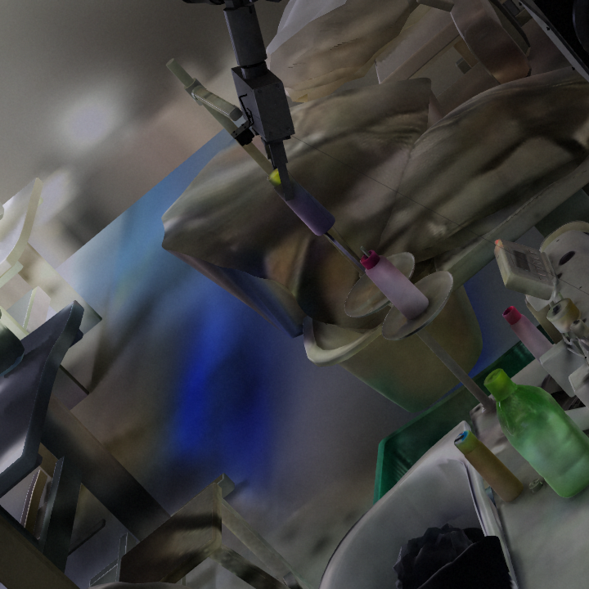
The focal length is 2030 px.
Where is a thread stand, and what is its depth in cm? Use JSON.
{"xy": [367, 295], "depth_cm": 306.2}
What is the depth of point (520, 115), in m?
3.907
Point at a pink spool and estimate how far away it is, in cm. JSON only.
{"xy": [403, 301], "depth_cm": 289.8}
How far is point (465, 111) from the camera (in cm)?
407.5
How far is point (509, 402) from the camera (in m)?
2.822
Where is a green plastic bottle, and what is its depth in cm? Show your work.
Pixel: (583, 464)
Endpoints: (509, 395), (588, 485)
Size in pixels = sqrt((588 - 509)**2 + (485 - 395)**2) = 120 px
True size ~ 17.2 cm
Distance = focal length * true size / size in pixels = 2030 * 17.2 / 120 = 291.0 cm
